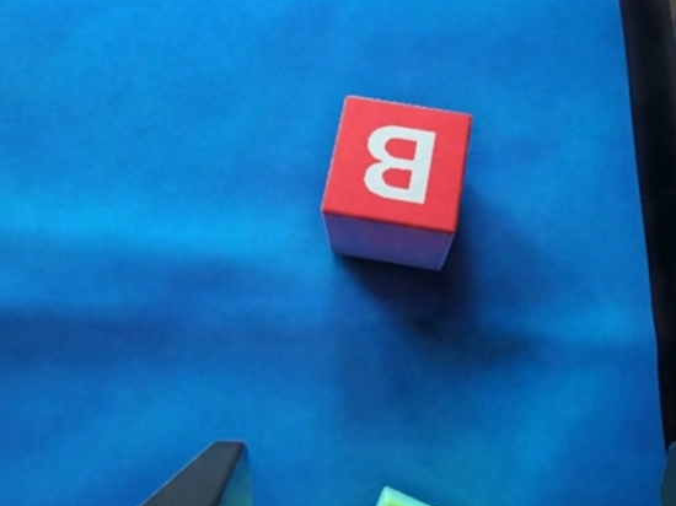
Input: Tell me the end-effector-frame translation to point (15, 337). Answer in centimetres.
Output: 10.3 cm to the left / 1.8 cm down / 7.0 cm forward
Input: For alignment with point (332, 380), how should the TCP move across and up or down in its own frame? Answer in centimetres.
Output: 2.1 cm to the left / 2.6 cm down
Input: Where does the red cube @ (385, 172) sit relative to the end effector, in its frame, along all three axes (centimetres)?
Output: 0.8 cm to the left / 2.6 cm up / 6.5 cm forward
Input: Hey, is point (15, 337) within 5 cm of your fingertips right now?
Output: no
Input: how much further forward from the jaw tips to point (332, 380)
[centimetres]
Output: 6.3 cm
